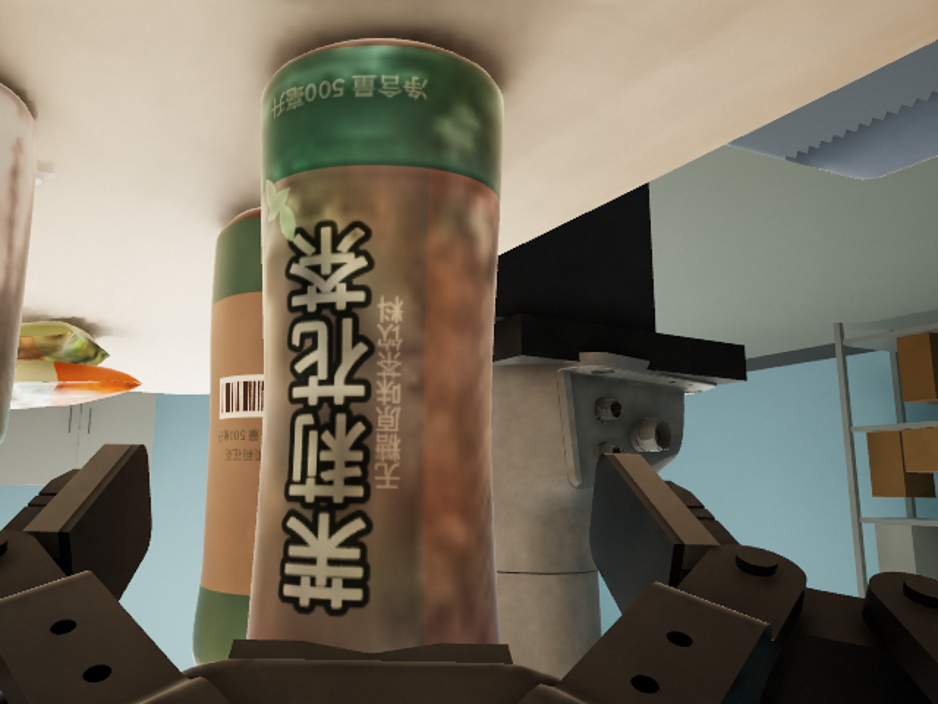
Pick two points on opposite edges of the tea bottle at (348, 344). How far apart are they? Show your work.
Physical span: about 5.4 cm
Endpoints: (264, 344), (492, 346)
Span in pixels = sqrt((492 - 264)^2 + (346 - 344)^2) = 228 px
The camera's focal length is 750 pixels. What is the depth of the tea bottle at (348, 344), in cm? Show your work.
Distance = focal length * physical span / span in pixels = 750 * 5.4 / 228 = 17.8 cm
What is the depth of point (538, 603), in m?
0.484
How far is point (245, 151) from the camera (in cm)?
24.6
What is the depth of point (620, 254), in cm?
53.6
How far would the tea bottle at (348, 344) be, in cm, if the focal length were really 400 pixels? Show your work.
Distance = focal length * physical span / span in pixels = 400 * 5.4 / 228 = 9.5 cm
